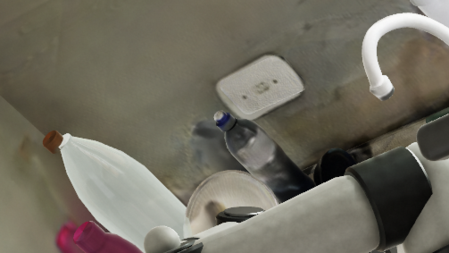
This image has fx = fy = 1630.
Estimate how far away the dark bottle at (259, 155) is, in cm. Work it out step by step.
True size ≈ 5.9 cm
Opposite edges: (246, 168), (274, 141)
Size in pixels = √((274 − 246)² + (168 − 141)²) = 39 px
Depth = focal length × true size / size in pixels = 1630 × 5.9 / 39 = 246.6 cm
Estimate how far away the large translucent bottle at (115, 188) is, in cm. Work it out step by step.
True size ≈ 10.6 cm
Opposite edges: (91, 213), (140, 163)
Size in pixels = √((140 − 91)² + (213 − 163)²) = 70 px
Depth = focal length × true size / size in pixels = 1630 × 10.6 / 70 = 246.8 cm
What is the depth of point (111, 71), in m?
2.421
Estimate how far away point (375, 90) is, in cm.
199.0
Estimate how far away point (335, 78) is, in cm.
238.4
